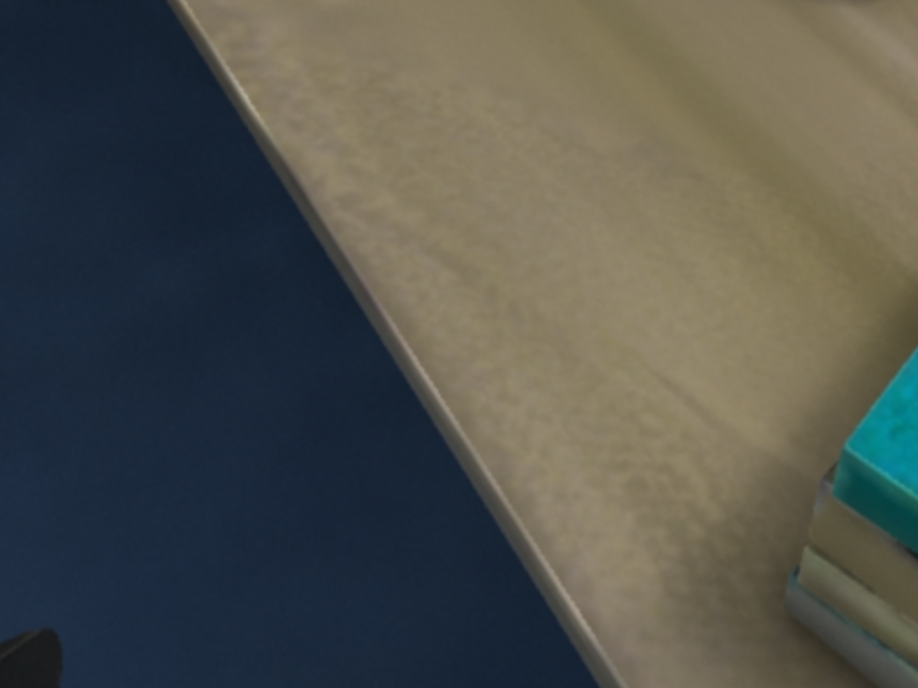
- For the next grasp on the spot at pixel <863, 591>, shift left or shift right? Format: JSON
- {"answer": "right"}
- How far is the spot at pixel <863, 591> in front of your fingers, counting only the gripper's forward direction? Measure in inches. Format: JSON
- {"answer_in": 7.6}
